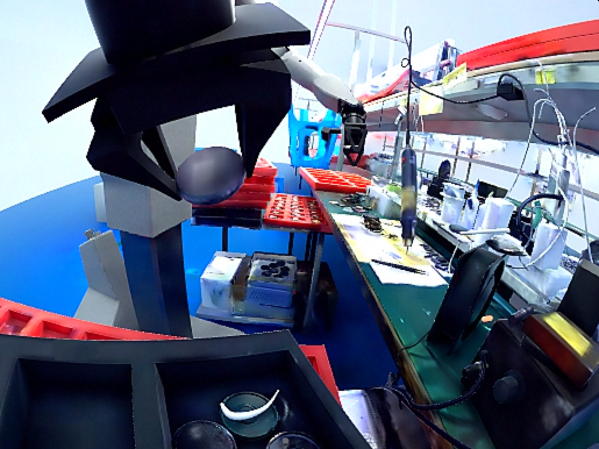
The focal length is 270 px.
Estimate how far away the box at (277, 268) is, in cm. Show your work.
Actual size ≈ 24.5 cm
Edge pixels: (249, 266), (296, 270)
Size in pixels = √((296 − 249)² + (270 − 266)²) = 47 px
Depth = focal length × actual size ÷ size in pixels = 270 × 24.5 ÷ 47 = 140.7 cm
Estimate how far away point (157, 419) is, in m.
0.127
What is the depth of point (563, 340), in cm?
11.5
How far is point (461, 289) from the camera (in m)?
0.242
